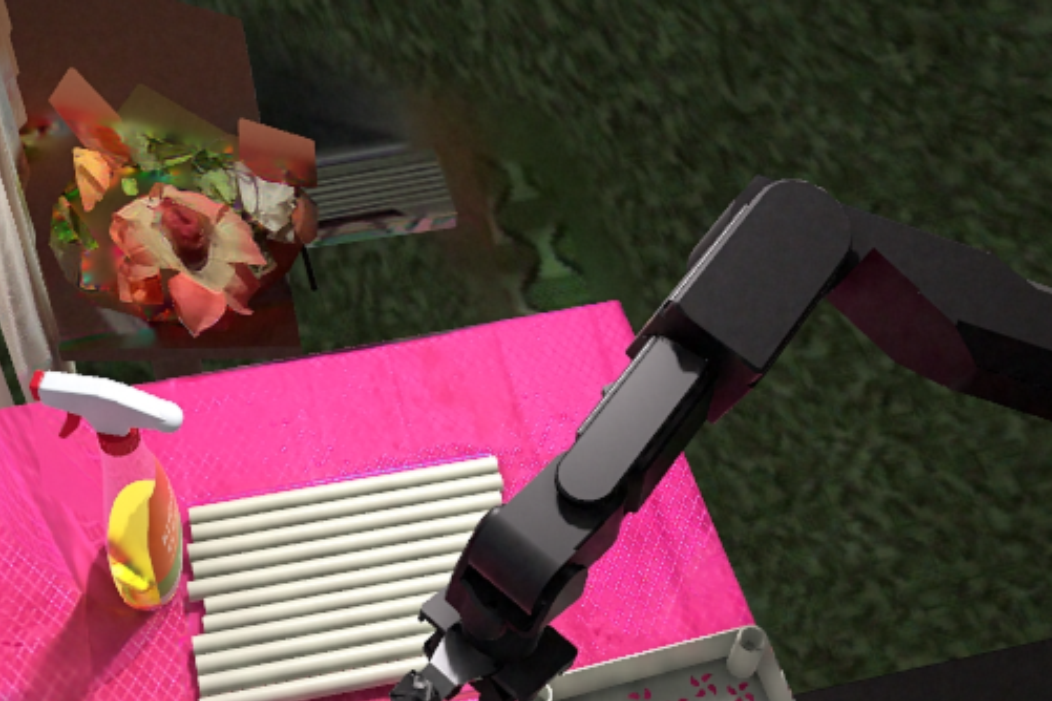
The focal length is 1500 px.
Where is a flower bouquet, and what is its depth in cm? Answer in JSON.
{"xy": [175, 202], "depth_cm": 161.8}
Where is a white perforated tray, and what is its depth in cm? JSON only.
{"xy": [752, 657], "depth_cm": 124.6}
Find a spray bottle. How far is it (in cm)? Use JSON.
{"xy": [150, 565], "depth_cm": 123.1}
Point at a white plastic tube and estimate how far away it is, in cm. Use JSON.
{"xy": [259, 697], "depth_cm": 123.6}
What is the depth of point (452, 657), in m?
1.035
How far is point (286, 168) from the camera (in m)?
1.684
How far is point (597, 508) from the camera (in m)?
1.002
